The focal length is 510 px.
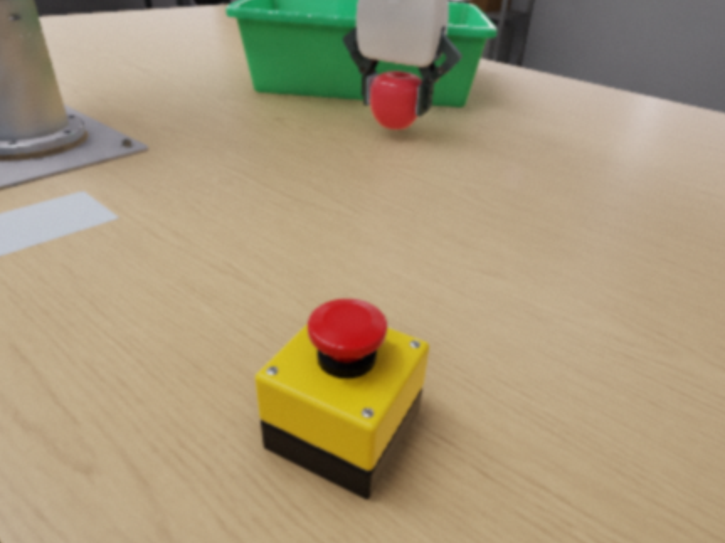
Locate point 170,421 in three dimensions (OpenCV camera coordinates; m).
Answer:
(-0.109, 0.087, 0.304)

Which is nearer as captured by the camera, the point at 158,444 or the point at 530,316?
the point at 158,444

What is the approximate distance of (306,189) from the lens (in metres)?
0.564

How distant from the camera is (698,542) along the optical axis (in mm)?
247

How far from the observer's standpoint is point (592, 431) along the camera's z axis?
0.993ft

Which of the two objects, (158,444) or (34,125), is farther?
(34,125)

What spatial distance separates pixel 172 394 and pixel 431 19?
500 mm

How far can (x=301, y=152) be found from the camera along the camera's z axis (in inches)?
25.62

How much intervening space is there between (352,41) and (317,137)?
13.2 centimetres

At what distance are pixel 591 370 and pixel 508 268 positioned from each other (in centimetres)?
12.9

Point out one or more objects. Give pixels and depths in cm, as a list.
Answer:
- red fruit [401,93]: 65.1 cm
- stop button [330,387]: 25.0 cm

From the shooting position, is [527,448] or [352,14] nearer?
[527,448]

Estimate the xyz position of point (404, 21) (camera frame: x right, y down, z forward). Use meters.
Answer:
(0.053, -0.297, 0.604)

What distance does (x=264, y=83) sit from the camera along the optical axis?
839 millimetres

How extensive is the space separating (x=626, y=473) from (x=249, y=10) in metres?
0.755

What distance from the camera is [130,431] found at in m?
0.297

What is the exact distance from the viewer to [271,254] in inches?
17.83

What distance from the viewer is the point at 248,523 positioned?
0.254 metres
